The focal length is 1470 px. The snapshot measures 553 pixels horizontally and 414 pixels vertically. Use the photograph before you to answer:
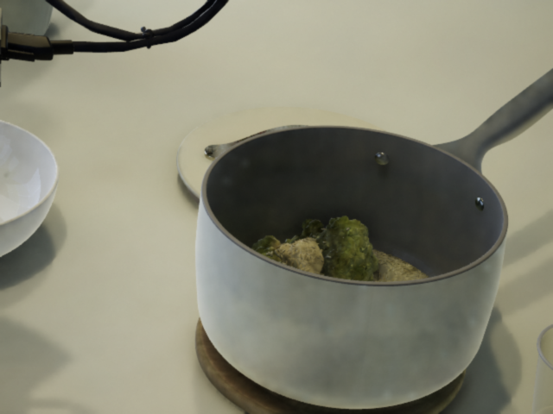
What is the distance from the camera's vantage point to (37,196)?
110.7 cm

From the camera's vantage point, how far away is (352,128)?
103.5 centimetres

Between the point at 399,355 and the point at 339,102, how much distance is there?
0.477 m

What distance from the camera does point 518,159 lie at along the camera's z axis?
1.270 metres

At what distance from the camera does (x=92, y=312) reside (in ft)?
3.376

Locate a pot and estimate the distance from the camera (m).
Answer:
[243, 203], 1.033 m

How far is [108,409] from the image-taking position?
3.086ft

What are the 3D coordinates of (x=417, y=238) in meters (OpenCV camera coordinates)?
(0.101, 0.023, 1.058)

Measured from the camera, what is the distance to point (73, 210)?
3.745 feet

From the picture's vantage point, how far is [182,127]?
1272 millimetres

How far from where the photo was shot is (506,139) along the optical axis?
1.061 meters

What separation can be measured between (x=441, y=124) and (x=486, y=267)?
42.3 cm

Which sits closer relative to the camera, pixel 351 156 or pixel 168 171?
pixel 351 156

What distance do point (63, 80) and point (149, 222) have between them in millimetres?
249

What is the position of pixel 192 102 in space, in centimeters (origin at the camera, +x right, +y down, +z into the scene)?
(-7.5, -9.4, 131.4)

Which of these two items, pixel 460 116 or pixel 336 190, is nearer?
pixel 336 190

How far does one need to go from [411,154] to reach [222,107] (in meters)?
0.316

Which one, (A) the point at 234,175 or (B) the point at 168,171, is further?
(B) the point at 168,171
